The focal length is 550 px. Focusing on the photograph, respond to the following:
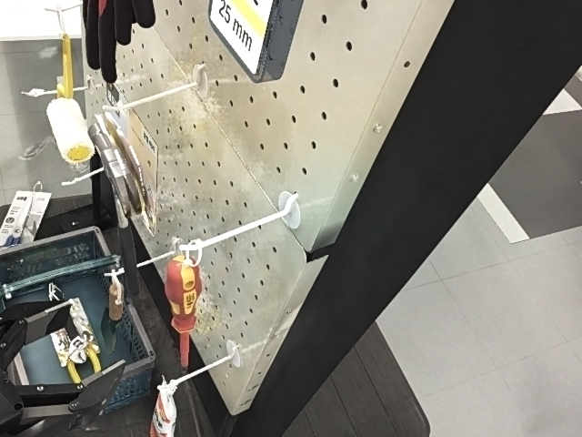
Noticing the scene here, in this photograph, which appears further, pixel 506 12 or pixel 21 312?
pixel 21 312

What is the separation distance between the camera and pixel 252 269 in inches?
22.46

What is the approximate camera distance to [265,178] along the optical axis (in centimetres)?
49.2

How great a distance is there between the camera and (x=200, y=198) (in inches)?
25.07

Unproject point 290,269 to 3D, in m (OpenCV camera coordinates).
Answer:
(0.000, 0.047, 0.501)

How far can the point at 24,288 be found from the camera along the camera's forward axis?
2.714 feet

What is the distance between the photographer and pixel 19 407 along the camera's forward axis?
1.179 feet

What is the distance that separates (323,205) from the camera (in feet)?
1.39

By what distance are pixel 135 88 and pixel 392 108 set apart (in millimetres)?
472

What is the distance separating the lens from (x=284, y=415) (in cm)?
70.1

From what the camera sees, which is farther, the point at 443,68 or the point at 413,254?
the point at 413,254

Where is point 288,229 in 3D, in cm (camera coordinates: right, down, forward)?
(-0.2, 1.0, 48.4)

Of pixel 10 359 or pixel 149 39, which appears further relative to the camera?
pixel 149 39

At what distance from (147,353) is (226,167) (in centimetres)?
49.3

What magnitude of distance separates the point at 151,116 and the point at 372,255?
0.37m

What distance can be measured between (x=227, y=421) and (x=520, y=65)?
64.8 centimetres

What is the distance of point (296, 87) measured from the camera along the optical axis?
40.7cm
